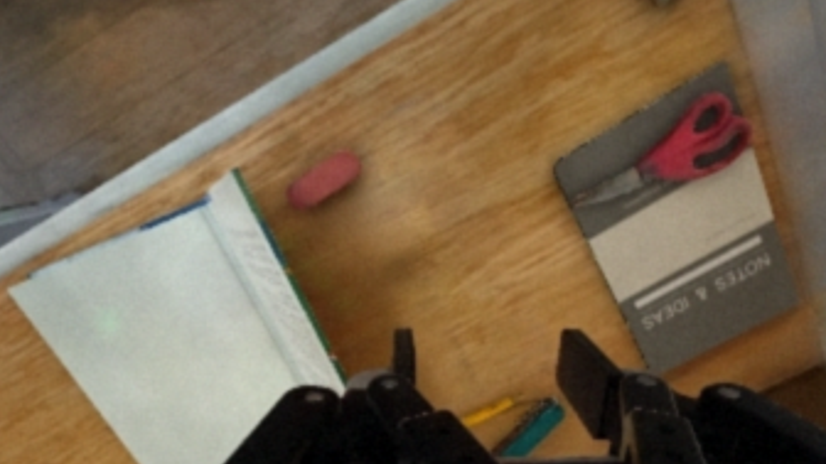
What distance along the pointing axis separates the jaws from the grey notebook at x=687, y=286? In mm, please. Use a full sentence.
Only counting the approach direction, the grey notebook at x=687, y=286 is forward of the fingertip plane by 188 mm.
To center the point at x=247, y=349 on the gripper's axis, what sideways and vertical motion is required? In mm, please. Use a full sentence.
To line the gripper up with the point at x=247, y=349 in its own frame, it should move 141 mm to the left and 71 mm down.
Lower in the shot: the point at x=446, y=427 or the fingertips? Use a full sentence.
The point at x=446, y=427 is lower in the shot.
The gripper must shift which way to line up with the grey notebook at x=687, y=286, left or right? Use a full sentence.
Horizontally, the grey notebook at x=687, y=286 is offset from the gripper to the right.
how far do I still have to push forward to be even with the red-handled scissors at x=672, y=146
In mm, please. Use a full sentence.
Only counting the approach direction, the red-handled scissors at x=672, y=146 are forward of the fingertip plane by 175 mm.
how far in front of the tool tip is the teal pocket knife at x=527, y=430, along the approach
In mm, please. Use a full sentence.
The gripper's remaining advance to be level with the teal pocket knife at x=527, y=430 is 181 mm.
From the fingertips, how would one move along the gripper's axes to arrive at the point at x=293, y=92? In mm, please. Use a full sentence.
I can touch the point at x=293, y=92 with my fingertips by moving 99 mm to the left, 104 mm up and 198 mm forward.
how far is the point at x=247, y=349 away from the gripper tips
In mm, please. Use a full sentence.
Measured from the fingertips, the point at x=247, y=349 is 227 mm away.
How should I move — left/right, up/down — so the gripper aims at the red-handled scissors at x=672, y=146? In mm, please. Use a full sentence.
The lateral and vertical move bringing the gripper in line with the red-handled scissors at x=672, y=146 is 160 mm to the right and 70 mm up.
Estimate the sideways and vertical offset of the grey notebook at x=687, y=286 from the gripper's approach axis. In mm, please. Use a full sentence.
The alignment correction needed for the grey notebook at x=687, y=286 in the gripper's frame is 198 mm to the right and 36 mm down.
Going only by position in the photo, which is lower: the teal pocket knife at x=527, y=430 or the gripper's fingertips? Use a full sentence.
The teal pocket knife at x=527, y=430 is lower in the photo.
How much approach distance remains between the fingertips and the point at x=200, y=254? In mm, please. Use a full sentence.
The gripper's remaining advance to be level with the point at x=200, y=254 is 162 mm.
